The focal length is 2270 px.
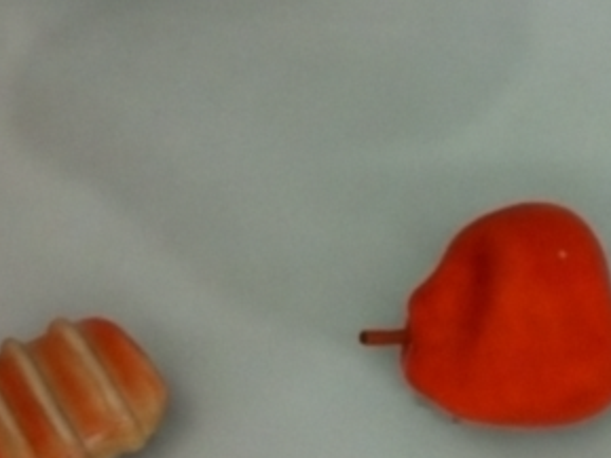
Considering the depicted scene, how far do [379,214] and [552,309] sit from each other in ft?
0.470

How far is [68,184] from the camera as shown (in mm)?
951

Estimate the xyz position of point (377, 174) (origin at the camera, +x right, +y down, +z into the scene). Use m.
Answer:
(0.030, -0.023, 0.934)

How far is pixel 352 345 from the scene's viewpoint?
2.873 feet

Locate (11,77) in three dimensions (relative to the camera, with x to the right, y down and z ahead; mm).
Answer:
(-127, -66, 998)

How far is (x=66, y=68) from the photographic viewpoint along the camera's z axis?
3.273ft

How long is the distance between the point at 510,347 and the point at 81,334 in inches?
6.41

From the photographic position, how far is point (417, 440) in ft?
2.761

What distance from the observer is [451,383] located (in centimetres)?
81.2

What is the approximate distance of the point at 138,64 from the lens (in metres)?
0.994

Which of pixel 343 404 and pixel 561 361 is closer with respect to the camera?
pixel 561 361

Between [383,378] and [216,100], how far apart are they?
17.1 centimetres

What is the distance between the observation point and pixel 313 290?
2.941 feet

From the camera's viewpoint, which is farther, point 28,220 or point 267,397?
point 28,220

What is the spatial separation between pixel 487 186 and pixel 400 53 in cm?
8.8

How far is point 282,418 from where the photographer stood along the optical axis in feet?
2.808
